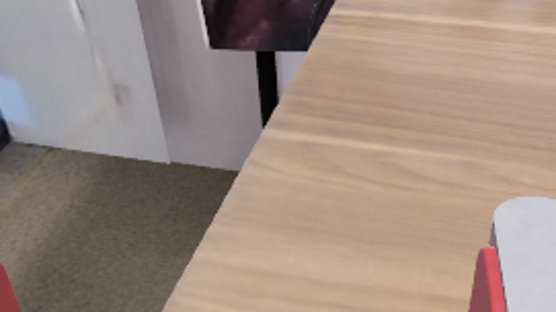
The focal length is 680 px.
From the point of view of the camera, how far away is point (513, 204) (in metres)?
0.14

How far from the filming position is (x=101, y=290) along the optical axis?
4.933ft

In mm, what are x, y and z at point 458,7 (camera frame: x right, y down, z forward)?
(140, -114, 538)

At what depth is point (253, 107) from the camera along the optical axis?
169.7 centimetres

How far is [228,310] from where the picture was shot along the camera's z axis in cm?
30.3

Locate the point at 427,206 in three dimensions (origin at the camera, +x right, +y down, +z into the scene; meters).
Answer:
(0.078, 0.026, 0.352)

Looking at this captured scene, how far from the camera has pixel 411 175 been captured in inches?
14.69

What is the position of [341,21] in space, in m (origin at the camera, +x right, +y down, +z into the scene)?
(0.049, -0.101, 0.530)

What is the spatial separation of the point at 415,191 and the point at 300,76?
0.14 meters

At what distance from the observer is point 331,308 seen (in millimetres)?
300

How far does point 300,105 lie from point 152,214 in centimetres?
131.8

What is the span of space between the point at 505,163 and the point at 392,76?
0.11 meters

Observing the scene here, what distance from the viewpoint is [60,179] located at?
6.045 ft

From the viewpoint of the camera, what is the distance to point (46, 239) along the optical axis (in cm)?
165.3

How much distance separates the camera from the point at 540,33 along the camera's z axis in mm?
495
